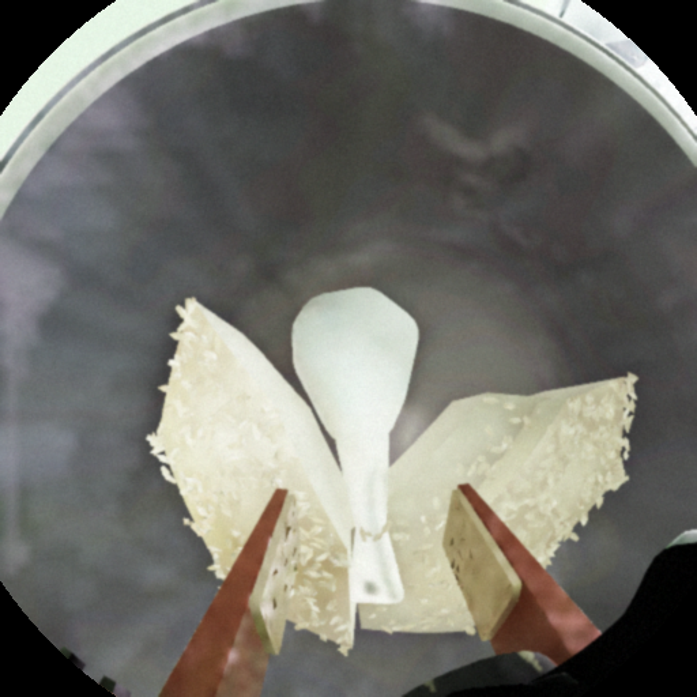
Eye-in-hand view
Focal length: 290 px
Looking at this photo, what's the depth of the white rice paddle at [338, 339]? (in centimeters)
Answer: about 14.4 cm
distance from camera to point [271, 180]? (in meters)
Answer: about 0.093 m
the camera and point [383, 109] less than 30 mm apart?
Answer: nope
